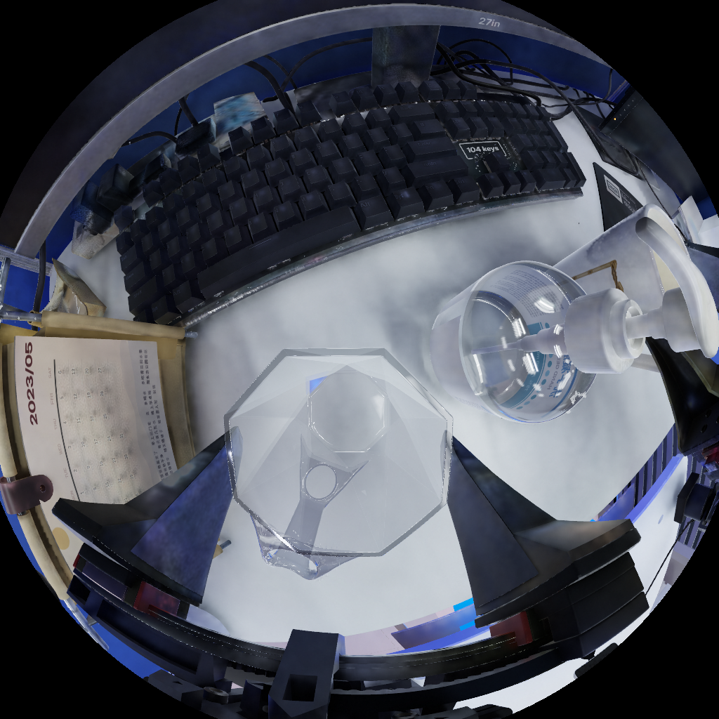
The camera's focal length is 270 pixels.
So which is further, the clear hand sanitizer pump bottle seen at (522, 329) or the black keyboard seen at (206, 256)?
the black keyboard
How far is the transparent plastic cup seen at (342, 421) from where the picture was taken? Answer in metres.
0.179 metres
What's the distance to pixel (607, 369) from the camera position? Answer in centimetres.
6.3 centimetres
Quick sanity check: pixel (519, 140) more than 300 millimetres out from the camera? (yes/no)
no
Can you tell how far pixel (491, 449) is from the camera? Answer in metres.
0.184 metres
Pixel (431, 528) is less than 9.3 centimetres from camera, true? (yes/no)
no
